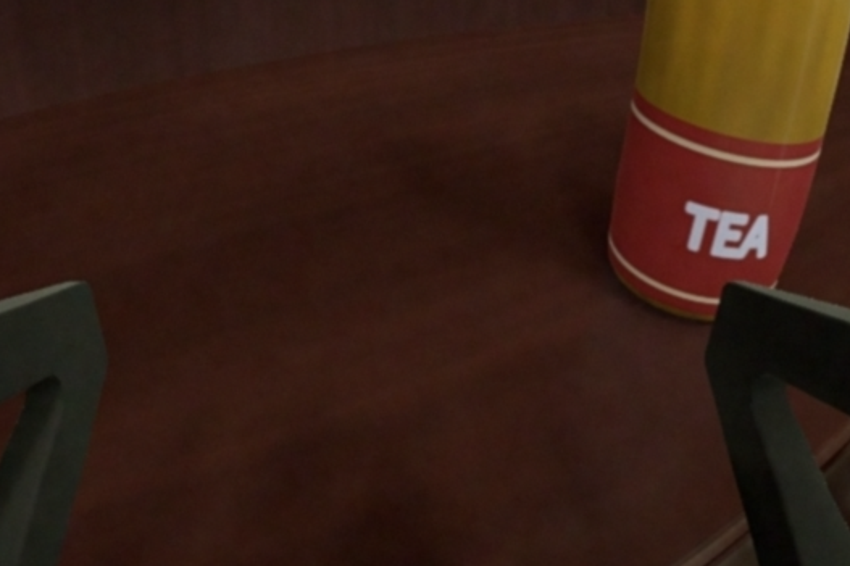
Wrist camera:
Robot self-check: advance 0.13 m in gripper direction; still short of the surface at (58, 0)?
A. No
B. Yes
B.
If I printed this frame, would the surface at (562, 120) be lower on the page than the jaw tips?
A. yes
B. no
B.
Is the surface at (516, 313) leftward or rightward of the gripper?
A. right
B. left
A.
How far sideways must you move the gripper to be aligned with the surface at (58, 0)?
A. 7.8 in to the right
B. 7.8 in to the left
B.
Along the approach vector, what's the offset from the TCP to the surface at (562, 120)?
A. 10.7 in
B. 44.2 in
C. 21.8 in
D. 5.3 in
A.
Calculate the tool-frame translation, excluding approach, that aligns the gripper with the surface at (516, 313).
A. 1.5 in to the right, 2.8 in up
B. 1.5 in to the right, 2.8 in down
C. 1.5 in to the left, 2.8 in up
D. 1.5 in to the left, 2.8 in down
B.
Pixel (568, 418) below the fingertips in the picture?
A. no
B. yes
B.
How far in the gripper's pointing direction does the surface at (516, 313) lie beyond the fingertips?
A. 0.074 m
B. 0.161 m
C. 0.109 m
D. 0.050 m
C.
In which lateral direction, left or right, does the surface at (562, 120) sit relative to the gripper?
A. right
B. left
A.
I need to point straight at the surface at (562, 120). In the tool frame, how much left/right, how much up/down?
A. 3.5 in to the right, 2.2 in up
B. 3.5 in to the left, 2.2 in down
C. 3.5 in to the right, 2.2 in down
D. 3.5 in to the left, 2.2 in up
C.
